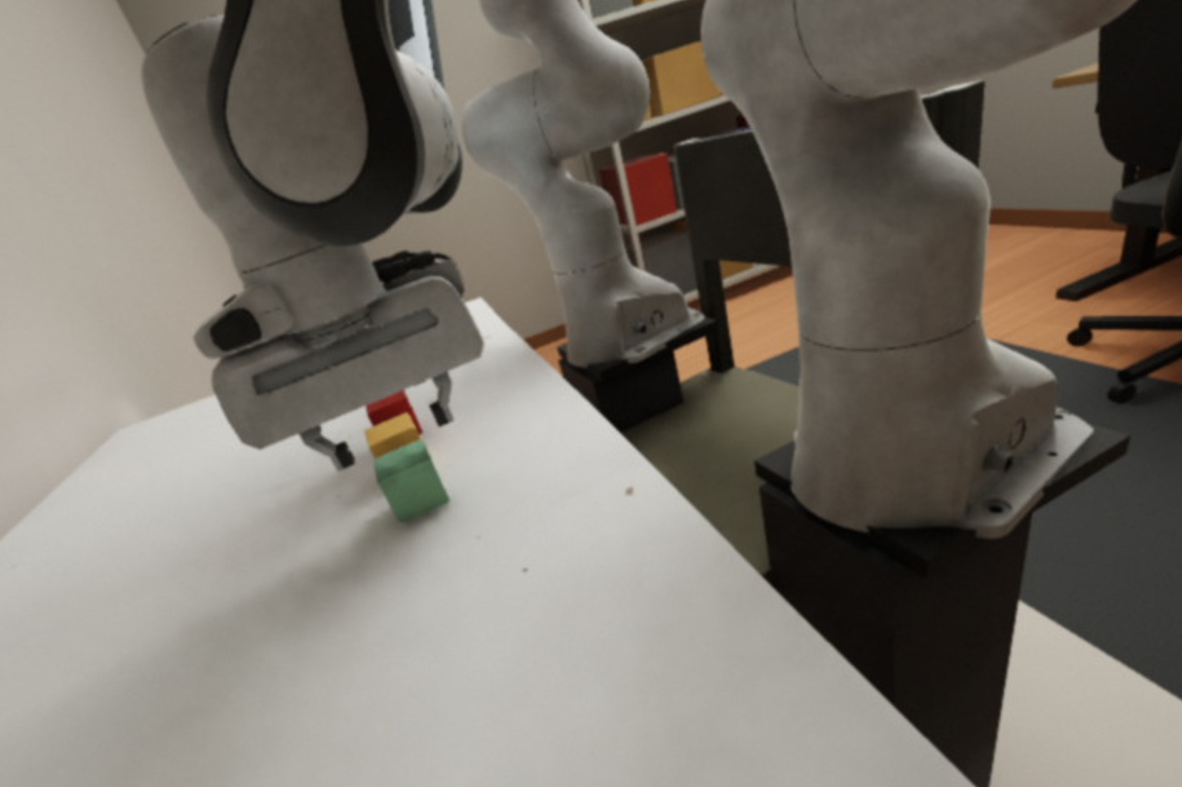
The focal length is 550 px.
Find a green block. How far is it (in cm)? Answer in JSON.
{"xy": [405, 478], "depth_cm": 46.3}
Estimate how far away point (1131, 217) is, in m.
1.380
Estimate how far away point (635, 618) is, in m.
0.320
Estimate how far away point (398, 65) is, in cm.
26.9
